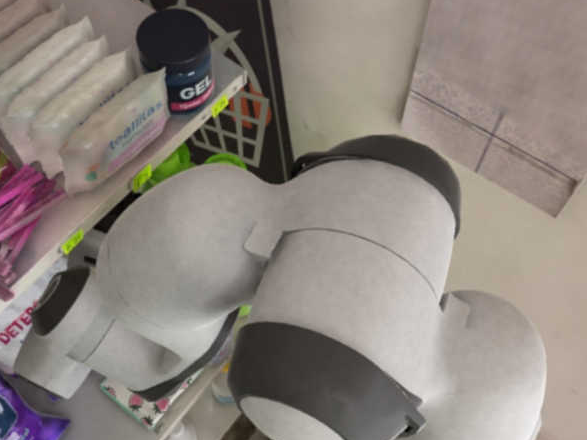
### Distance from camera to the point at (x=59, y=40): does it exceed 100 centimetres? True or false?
False

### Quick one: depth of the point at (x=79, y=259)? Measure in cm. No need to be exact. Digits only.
77

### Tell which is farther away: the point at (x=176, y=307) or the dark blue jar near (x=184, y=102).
dark blue jar near (x=184, y=102)

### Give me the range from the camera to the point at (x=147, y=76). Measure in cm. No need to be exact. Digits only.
66

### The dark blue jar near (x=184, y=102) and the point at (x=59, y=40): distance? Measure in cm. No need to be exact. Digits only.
14

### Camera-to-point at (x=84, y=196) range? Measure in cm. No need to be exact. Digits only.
69

